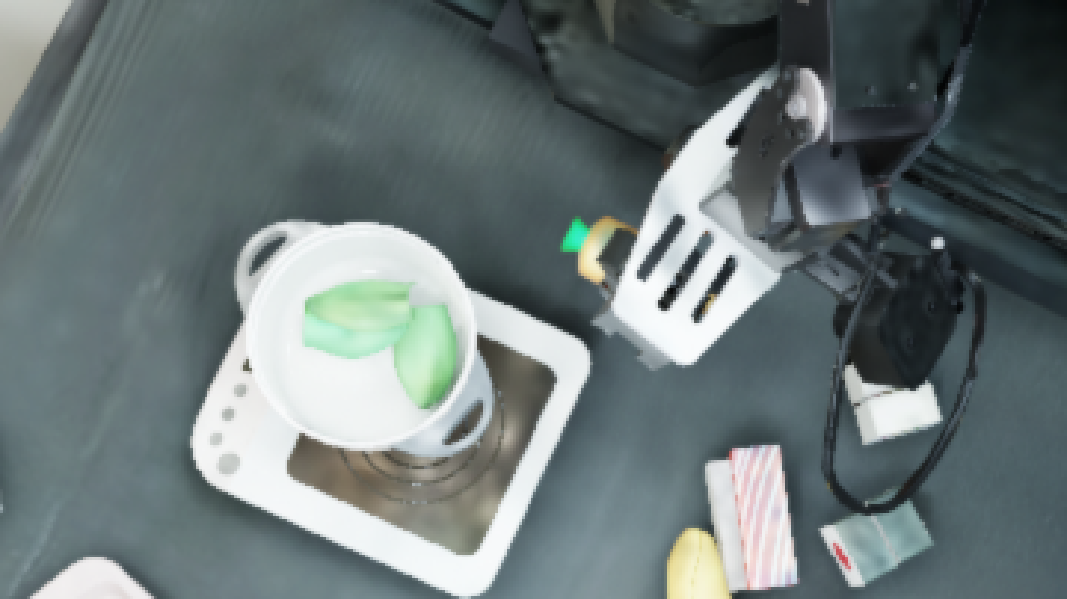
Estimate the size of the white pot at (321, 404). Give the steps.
Actual size: about 11.5 cm
Edge pixels: (246, 339), (476, 339)
Apparent size = 476 - 246 = 230 px
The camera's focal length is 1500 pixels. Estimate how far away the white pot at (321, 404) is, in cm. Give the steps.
Depth = focal length * actual size / apparent size = 1500 * 11.5 / 230 = 75.0 cm
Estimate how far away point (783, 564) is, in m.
0.81
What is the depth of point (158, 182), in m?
0.84
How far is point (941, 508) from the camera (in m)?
0.86
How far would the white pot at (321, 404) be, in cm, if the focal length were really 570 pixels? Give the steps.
Depth = focal length * actual size / apparent size = 570 * 11.5 / 230 = 28.5 cm
